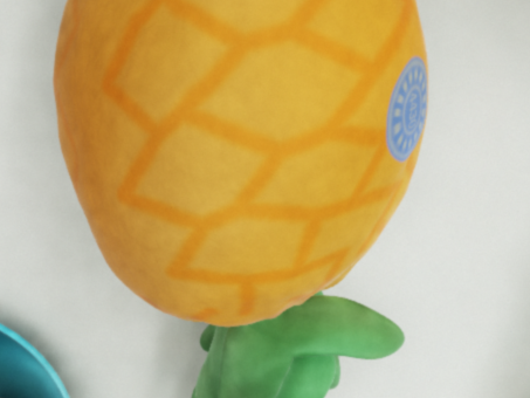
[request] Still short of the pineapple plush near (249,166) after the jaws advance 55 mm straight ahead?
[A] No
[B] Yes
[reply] A
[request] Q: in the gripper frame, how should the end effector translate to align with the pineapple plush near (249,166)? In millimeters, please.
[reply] Left by 9 mm, up by 5 mm.
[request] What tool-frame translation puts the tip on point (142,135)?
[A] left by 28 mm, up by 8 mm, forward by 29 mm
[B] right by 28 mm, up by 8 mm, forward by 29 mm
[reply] A
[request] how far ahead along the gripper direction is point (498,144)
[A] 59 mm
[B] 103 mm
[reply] B
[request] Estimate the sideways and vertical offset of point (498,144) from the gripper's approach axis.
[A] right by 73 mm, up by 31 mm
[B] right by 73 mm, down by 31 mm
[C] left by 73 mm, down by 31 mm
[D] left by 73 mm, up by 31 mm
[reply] B
